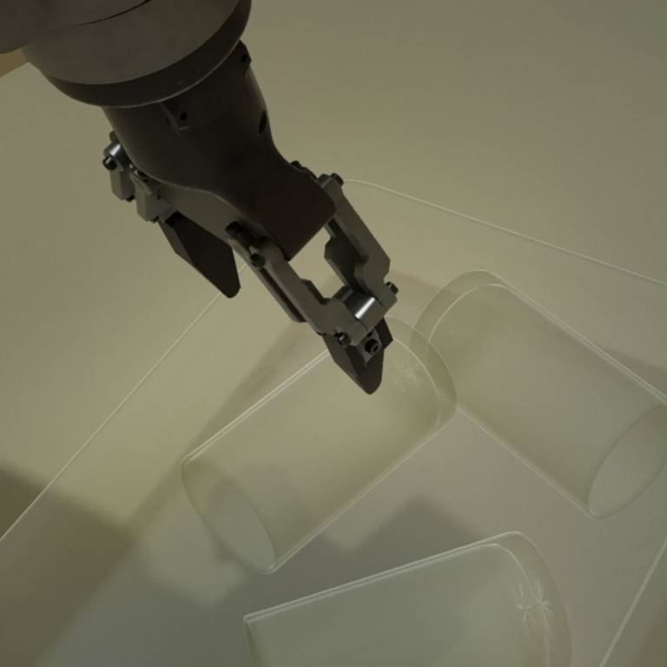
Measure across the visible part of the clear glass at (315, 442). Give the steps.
Real size ≈ 13.1 cm
Edges: (209, 531), (432, 345)
Apparent size = √((432 − 209)² + (531 − 345)²) = 290 px
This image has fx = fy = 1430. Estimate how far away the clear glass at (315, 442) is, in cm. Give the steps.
Distance from the camera = focal length × real size ÷ apparent size = 1430 × 13.1 ÷ 290 = 64.6 cm
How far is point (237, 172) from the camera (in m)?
0.464
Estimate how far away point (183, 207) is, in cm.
51.4
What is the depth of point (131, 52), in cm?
39.6
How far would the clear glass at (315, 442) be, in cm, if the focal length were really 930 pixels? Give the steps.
Distance from the camera = focal length × real size ÷ apparent size = 930 × 13.1 ÷ 290 = 42.0 cm
